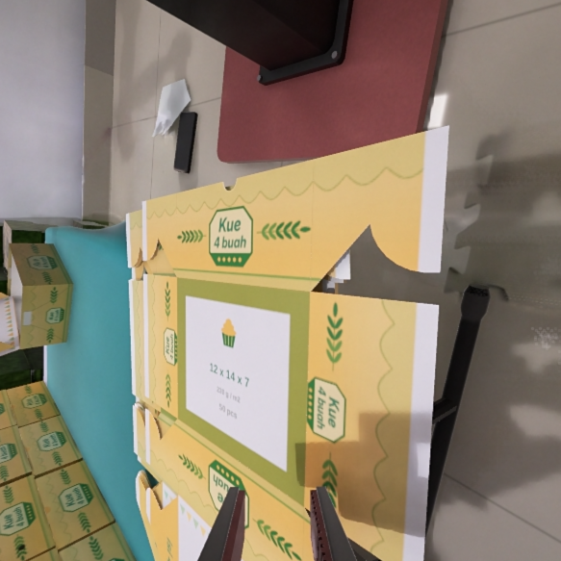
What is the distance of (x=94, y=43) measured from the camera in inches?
48.12

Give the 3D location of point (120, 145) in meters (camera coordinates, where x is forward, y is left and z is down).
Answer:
(1.263, 0.603, -0.507)

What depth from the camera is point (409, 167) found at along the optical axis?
0.447 feet

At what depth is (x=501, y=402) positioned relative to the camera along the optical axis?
423mm

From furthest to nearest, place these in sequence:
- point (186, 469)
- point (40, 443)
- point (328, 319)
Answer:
1. point (40, 443)
2. point (186, 469)
3. point (328, 319)

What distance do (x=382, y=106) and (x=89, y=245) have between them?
1.540 feet

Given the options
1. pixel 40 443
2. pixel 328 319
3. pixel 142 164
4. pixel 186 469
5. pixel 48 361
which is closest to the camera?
pixel 328 319

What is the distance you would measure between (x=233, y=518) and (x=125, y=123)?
1.391m

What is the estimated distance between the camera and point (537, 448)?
399 mm

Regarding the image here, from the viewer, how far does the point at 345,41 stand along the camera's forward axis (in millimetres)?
522

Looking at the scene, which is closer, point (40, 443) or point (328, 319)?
point (328, 319)

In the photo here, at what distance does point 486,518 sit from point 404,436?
1.465ft

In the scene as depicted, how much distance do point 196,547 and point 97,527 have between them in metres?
0.262

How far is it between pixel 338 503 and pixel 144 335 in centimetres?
23.0

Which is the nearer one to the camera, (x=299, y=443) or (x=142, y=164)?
(x=299, y=443)

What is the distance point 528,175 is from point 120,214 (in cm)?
128.0

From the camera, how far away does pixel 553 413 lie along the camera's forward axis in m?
0.387

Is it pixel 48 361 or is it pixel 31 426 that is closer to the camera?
pixel 31 426

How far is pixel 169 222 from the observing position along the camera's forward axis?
0.910 feet

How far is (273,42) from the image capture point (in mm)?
528

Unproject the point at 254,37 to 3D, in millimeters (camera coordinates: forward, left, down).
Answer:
(518, 40, -373)

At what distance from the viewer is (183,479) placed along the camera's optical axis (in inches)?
10.91

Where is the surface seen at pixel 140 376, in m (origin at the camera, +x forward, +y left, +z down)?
(0.339, 0.144, 0.099)
